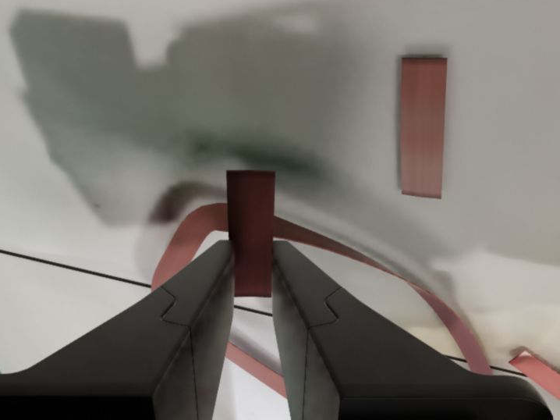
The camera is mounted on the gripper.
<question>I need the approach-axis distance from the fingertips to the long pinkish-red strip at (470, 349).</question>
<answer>3.5 centimeters</answer>
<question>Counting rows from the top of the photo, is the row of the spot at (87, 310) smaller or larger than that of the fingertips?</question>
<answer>larger</answer>
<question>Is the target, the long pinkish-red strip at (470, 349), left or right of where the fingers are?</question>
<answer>right</answer>
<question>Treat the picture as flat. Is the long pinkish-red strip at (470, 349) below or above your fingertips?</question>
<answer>below</answer>
